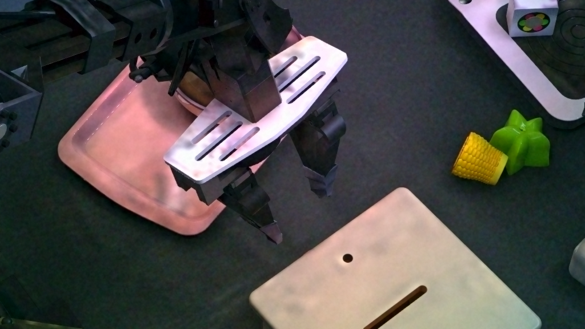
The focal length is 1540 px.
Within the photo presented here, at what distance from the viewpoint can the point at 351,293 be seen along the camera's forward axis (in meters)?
1.098

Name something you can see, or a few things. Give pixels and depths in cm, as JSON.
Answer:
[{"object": "green star shaped toy", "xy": [523, 147], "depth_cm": 126.3}]

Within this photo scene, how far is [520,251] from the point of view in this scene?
48.91 inches

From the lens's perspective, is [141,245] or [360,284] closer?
[360,284]

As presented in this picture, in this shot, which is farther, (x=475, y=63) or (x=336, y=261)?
(x=475, y=63)

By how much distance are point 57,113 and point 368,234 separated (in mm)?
333

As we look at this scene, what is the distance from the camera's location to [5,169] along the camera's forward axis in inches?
50.60

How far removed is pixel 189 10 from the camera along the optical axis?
3.143 feet

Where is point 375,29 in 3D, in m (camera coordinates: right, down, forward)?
(0.074, -0.120, 1.366)

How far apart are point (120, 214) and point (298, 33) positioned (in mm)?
218

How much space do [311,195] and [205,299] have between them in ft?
0.419

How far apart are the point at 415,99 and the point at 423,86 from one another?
0.052 feet

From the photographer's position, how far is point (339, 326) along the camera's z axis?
1.084 m

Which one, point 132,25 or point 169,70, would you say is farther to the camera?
point 169,70

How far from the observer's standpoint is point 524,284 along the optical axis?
122.6 centimetres

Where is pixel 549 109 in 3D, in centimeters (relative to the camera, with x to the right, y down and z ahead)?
(21.3, -4.6, 127.7)

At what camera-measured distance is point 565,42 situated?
131.5 cm

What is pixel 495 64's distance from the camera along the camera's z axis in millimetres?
1345
